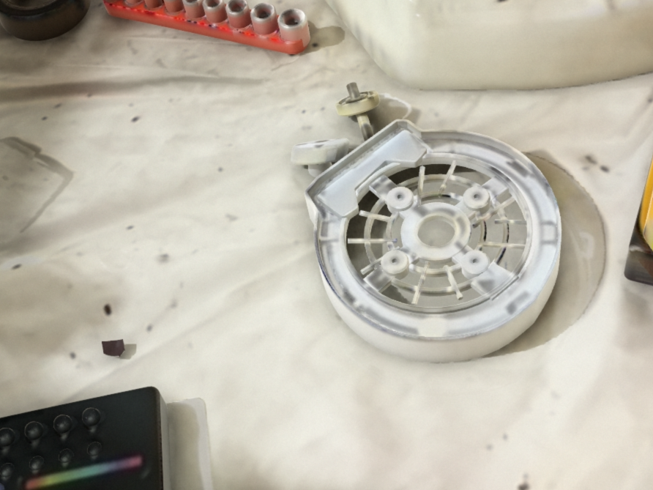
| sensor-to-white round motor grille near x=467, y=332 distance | 464mm |
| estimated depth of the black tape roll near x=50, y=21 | 609mm |
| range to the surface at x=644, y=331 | 473mm |
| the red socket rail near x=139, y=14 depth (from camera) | 612mm |
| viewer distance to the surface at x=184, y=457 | 467mm |
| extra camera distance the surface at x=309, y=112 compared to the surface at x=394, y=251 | 78mm |
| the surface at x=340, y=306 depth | 484mm |
